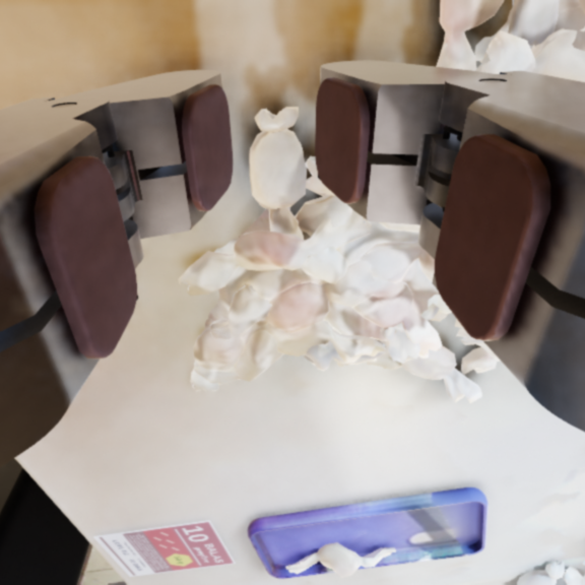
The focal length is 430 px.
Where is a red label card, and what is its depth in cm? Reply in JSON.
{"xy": [155, 555], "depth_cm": 33.7}
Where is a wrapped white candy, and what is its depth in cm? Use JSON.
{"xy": [278, 157], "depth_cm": 15.4}
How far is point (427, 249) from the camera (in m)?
0.102
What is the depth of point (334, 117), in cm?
11.6
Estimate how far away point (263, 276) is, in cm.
19.3
